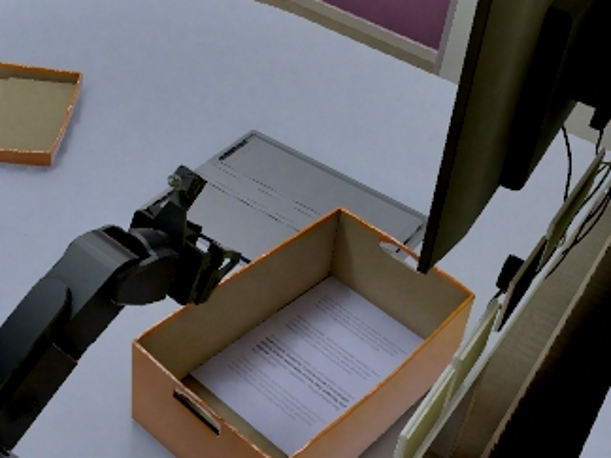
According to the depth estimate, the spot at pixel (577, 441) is 2.17 meters from the camera.
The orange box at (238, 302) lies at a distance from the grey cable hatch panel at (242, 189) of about 0.37 meters.
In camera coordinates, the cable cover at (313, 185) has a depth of 1.60 meters.
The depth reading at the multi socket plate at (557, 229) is 1.23 meters.
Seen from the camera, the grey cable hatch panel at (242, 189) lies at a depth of 1.57 meters.
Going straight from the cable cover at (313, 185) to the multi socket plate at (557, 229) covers 0.50 meters.
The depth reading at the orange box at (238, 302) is 1.24 meters.
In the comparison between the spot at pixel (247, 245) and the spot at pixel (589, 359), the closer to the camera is the spot at pixel (247, 245).
